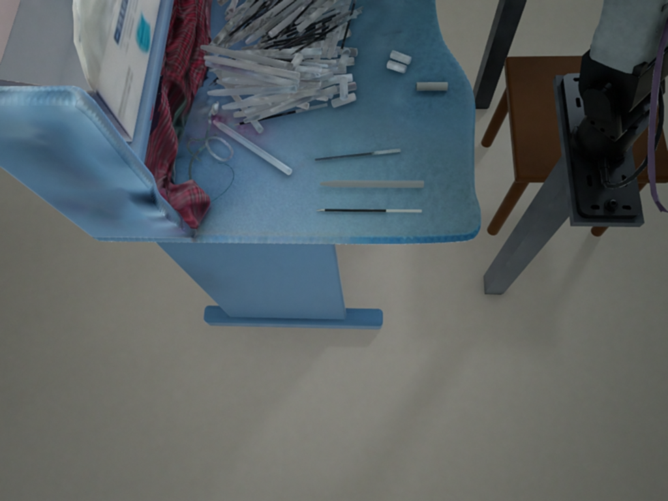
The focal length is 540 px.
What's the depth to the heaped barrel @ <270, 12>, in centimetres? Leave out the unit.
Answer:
73.5
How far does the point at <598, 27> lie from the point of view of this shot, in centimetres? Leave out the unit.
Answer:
51.9
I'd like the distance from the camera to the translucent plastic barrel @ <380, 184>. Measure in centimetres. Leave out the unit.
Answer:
66.3
